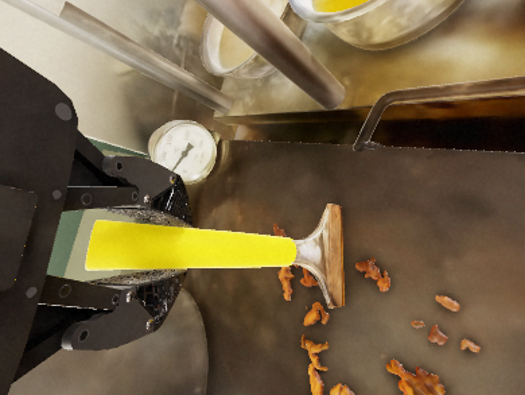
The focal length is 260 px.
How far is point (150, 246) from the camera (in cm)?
15.4
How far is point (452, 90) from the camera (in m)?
0.239
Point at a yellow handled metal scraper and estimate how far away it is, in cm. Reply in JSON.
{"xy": [164, 248], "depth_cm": 15.8}
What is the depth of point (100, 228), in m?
0.144
